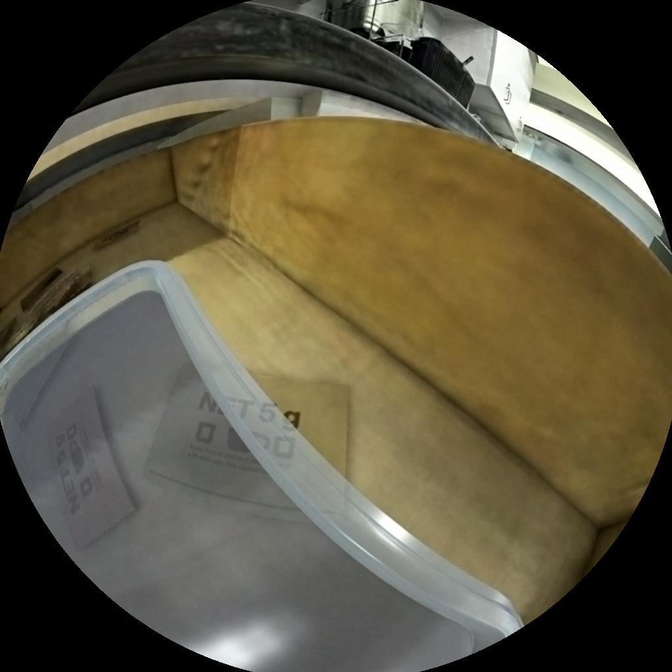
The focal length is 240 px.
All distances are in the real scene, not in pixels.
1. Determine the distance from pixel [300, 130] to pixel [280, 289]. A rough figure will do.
approximately 7 cm
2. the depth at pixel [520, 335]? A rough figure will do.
approximately 5 cm
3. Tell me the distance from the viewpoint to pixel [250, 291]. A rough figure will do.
approximately 11 cm
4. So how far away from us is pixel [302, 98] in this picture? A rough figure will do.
approximately 10 cm
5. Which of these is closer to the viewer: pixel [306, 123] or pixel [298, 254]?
pixel [306, 123]
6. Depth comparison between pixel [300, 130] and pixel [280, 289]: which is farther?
pixel [280, 289]
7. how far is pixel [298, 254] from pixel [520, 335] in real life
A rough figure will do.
approximately 9 cm
